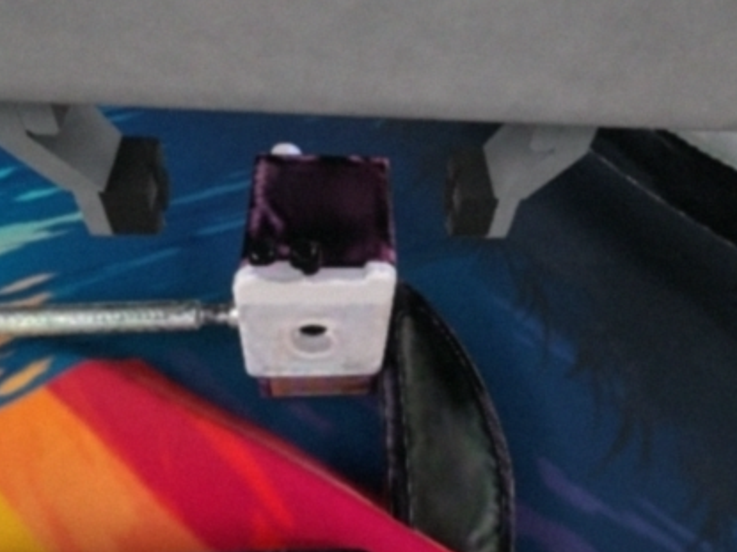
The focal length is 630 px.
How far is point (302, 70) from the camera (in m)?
0.106
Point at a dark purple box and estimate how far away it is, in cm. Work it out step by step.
Pixel: (322, 249)
Opposite edges: (240, 265), (393, 287)
Span in pixels = sqrt((393 - 240)^2 + (287 - 265)^2) = 155 px
Actual span: about 4.3 cm
Depth = focal length * actual span / span in pixels = 630 * 4.3 / 155 = 17.5 cm
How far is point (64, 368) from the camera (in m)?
0.223
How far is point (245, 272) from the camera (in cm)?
17.1
